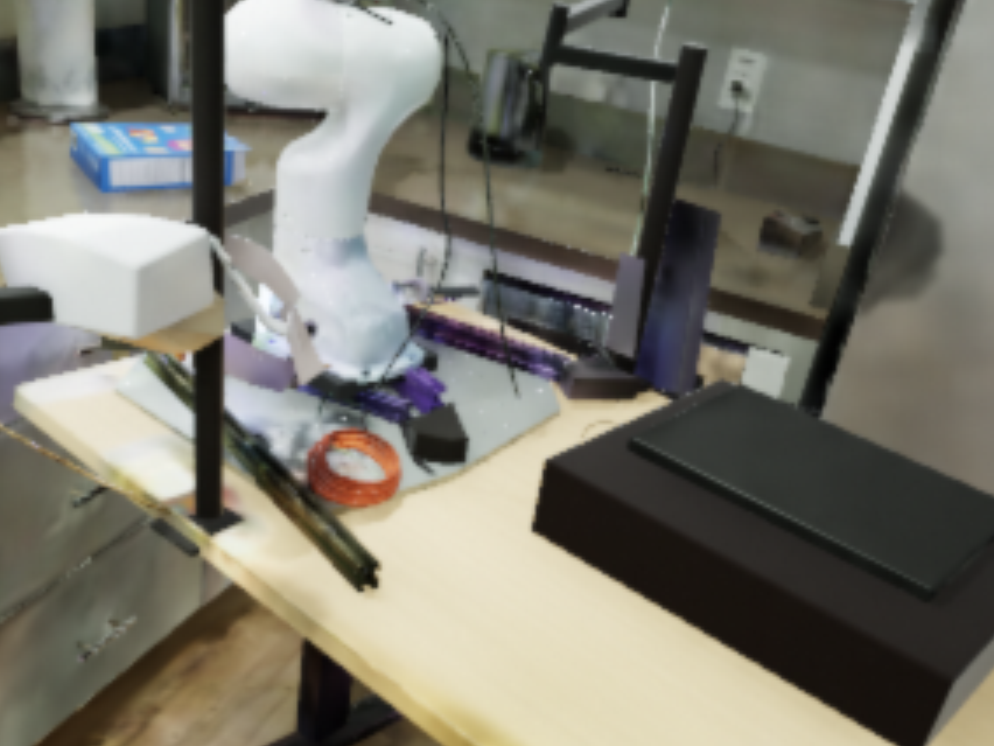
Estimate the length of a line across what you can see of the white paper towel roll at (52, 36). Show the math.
Real span: about 12.8 cm
Endpoints: (18, 37), (94, 35)
Apparent span = sqrt((94 - 18)^2 + (37 - 35)^2) = 76 px
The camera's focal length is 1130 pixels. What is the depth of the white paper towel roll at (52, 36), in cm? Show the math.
Depth = focal length * real span / apparent span = 1130 * 12.8 / 76 = 190.3 cm
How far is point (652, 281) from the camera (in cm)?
147.2
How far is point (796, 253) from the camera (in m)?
1.999
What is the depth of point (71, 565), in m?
1.768
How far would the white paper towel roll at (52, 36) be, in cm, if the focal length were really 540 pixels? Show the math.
Depth = focal length * real span / apparent span = 540 * 12.8 / 76 = 90.9 cm
